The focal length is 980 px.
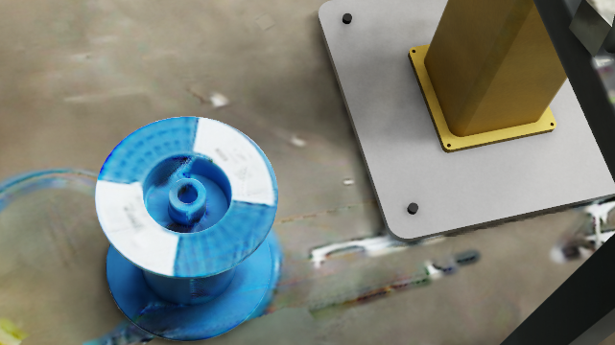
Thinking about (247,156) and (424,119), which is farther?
(424,119)

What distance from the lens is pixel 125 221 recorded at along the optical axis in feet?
3.94

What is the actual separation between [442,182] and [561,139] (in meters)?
0.22

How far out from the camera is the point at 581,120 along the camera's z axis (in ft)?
5.29

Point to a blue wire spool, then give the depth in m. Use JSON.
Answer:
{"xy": [221, 189], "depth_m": 1.290}

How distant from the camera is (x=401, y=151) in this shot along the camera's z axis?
1551mm

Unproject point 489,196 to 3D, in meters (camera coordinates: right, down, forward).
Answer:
(0.283, 0.038, 1.534)

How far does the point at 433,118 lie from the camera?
1.57 m

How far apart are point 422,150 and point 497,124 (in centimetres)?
12.5

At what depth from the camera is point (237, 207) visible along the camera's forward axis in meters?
1.23

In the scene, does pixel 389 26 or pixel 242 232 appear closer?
pixel 242 232

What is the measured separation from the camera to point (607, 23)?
552 mm

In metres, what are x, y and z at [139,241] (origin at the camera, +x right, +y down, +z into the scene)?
(-0.204, 0.083, 1.191)

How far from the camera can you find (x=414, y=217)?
150.5 centimetres

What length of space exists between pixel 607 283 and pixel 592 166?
3.003 feet

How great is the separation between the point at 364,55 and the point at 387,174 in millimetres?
220

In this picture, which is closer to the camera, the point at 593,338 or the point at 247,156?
the point at 593,338

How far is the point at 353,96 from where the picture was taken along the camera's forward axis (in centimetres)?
158.6
